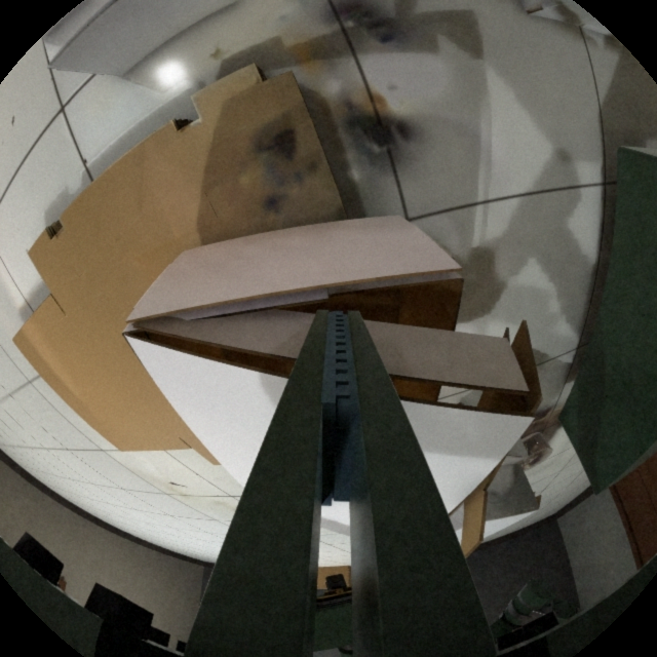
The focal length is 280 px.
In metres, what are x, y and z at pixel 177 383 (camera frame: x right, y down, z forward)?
(-0.079, 0.029, 0.132)

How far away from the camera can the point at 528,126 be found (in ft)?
0.624

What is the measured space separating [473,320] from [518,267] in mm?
94

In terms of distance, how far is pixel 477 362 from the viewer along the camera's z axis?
0.085 meters

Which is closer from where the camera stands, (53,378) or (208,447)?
(208,447)

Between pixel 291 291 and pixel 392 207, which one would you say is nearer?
pixel 291 291

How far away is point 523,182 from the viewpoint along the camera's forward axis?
22.9 centimetres

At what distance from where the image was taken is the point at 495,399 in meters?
0.105

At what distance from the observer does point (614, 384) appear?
0.247 m

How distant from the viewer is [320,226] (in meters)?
0.200

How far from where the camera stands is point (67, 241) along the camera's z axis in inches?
8.21

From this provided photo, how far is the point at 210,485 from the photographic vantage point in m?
0.675

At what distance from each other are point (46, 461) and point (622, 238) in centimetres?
214.9

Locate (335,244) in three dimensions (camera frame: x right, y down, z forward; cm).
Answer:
(0.4, -5.0, 16.4)

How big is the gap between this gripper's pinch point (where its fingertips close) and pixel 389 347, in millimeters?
23

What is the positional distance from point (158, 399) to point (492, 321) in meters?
0.496

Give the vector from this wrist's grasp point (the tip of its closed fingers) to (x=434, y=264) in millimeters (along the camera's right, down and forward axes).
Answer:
(51, -39, 49)

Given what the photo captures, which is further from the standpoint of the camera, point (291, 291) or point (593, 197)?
point (593, 197)

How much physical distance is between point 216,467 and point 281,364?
0.481 m

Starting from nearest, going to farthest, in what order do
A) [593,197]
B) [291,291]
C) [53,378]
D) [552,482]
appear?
1. [291,291]
2. [593,197]
3. [53,378]
4. [552,482]

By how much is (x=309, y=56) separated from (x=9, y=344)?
81.1 centimetres

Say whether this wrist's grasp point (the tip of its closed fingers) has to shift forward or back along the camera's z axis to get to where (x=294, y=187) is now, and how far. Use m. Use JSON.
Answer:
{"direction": "forward", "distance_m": 0.120}

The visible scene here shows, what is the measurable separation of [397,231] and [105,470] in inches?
47.08

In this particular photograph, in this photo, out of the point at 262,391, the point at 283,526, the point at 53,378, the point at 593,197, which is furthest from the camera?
the point at 53,378

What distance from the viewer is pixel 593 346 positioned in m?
0.291

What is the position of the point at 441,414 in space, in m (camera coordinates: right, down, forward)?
(0.033, 0.025, 0.076)

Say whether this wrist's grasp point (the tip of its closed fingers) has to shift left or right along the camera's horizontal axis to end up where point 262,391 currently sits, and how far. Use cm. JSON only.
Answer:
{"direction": "left", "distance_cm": 2.7}
